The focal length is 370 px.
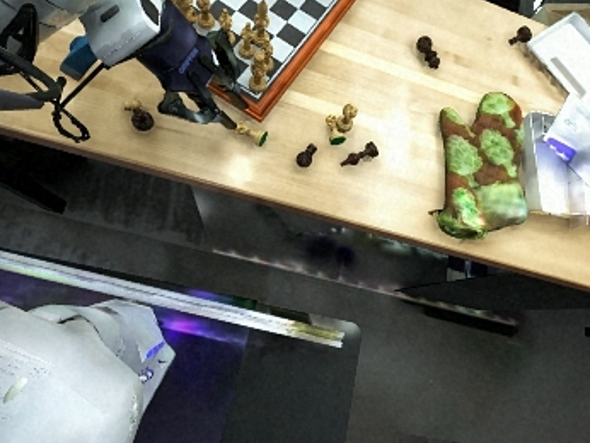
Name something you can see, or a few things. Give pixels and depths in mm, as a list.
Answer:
- white packet [568,132]: 641 mm
- white tray [572,57]: 745 mm

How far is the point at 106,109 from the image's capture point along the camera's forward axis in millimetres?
598

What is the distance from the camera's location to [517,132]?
2.098 ft

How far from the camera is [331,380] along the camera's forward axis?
67.6 centimetres

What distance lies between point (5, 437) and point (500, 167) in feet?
2.297

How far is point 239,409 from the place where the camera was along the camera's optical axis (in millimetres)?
652

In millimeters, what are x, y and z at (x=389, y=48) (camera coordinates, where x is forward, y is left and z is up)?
(689, -197, 348)

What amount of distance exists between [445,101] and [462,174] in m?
0.167

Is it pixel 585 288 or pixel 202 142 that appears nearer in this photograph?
pixel 202 142

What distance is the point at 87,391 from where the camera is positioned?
278mm

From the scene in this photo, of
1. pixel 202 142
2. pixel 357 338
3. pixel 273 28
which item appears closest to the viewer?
pixel 202 142

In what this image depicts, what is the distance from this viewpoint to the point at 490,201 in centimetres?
60.9

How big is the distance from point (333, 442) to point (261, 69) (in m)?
0.627

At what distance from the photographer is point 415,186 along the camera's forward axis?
0.629 m

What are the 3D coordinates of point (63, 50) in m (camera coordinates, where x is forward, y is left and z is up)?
(0.611, 0.347, 0.272)

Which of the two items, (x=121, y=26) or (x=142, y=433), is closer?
(x=121, y=26)

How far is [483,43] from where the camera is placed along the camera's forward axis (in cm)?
72.3

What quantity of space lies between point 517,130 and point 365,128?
0.297 m
